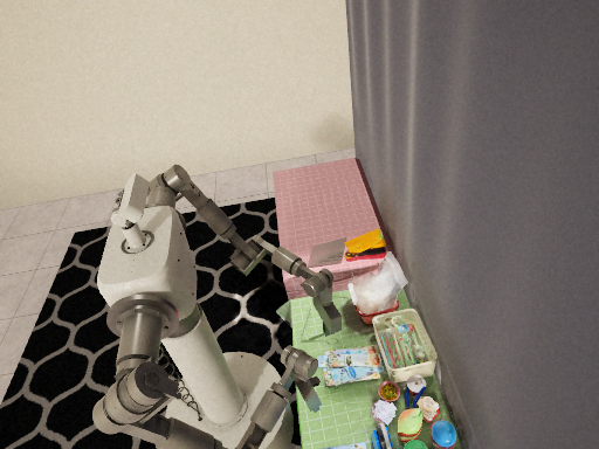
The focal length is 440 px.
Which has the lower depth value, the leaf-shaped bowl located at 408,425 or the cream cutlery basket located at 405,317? the leaf-shaped bowl
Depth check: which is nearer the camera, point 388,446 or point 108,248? point 108,248
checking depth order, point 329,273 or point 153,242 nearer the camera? point 153,242
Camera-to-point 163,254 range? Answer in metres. ~1.143 meters
